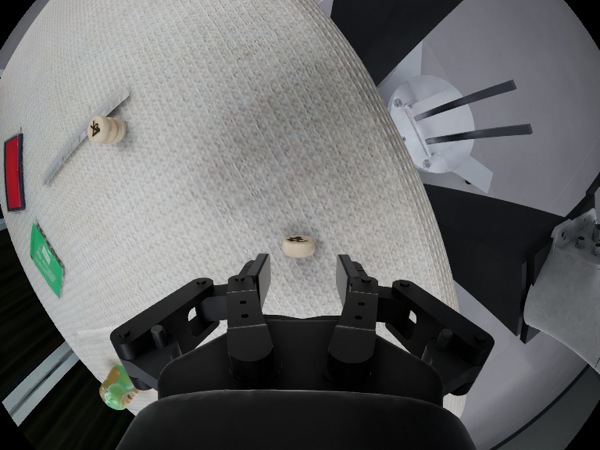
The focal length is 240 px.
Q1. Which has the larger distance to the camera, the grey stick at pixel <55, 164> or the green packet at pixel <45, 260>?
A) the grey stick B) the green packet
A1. B

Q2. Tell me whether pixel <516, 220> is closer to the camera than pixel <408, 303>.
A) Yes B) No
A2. B

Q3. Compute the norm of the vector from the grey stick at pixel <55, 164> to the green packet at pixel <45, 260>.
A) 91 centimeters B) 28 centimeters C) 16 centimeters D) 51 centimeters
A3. C

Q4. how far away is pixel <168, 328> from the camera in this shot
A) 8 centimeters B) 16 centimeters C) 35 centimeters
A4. A

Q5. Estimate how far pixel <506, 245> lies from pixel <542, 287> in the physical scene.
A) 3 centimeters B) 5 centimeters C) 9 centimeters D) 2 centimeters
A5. C

